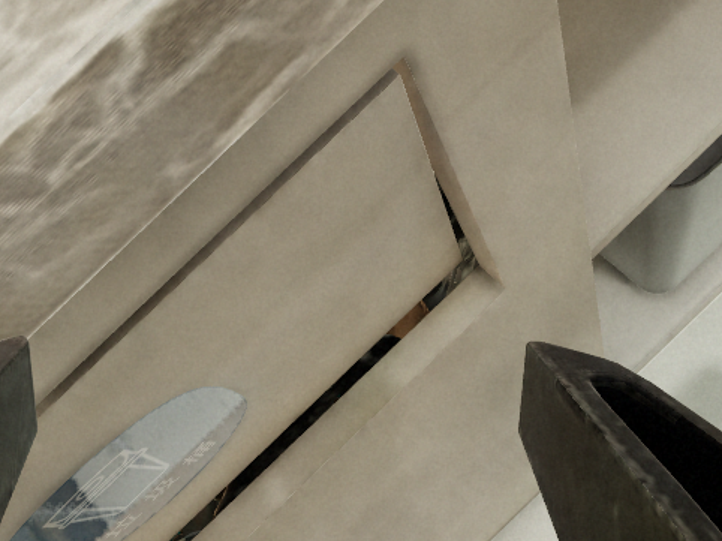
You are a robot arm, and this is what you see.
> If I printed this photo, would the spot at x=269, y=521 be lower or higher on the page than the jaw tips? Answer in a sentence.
The spot at x=269, y=521 is lower in the photo.
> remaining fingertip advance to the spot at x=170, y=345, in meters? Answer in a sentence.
Moving straight along its axis, the tool tip reaches the level of the spot at x=170, y=345 after 0.15 m.
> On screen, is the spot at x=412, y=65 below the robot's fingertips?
No.
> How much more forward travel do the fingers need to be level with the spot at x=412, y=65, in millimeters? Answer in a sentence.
In the pointing direction, the distance still to close between the jaws and the spot at x=412, y=65 is 154 mm.
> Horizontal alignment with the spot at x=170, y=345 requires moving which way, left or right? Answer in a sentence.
To grasp the spot at x=170, y=345, the jaws have to slide left.
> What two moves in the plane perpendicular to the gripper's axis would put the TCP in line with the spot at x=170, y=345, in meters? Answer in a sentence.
It's 0.03 m to the left and 0.07 m down in the gripper's frame.
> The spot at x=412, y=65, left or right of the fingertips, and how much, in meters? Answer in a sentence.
The sideways correction needed to align the end effector with the spot at x=412, y=65 is 0.03 m to the right.
